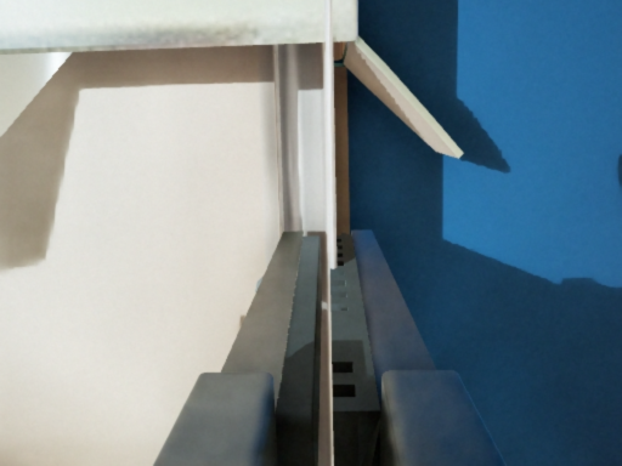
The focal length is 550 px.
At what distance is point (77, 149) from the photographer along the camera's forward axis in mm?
96

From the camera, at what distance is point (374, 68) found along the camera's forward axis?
78mm

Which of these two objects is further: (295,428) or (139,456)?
(139,456)

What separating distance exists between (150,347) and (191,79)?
4.9cm

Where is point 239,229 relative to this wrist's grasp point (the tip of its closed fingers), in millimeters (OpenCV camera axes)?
(-16, -6, 0)

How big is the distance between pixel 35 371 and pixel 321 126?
70 mm

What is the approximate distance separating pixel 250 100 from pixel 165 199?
2.3 centimetres

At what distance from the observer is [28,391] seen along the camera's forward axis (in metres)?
0.104

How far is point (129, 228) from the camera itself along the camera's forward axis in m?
0.098

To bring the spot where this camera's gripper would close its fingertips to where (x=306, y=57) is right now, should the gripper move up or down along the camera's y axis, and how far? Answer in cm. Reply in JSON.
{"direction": "up", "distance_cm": 3.7}

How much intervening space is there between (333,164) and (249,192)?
0.083 feet

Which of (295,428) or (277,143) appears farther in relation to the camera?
(277,143)

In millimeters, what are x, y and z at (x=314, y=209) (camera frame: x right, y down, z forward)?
(1, -4, 103)

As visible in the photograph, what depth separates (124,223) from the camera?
98 mm

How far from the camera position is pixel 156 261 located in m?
0.099

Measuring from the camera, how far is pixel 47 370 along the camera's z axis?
10.3 cm

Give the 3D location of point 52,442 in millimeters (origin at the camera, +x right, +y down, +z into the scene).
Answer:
(-50, 40, 106)

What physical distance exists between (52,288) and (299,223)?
0.047 meters

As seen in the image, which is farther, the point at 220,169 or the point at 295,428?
the point at 220,169

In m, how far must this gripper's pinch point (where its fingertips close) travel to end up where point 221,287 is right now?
0.020

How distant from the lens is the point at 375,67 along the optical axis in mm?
77

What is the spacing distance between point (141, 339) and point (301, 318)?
0.051 meters

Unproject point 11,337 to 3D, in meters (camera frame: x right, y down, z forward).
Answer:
(-0.056, 0.020, 0.102)

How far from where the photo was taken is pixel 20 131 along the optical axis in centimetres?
9.6
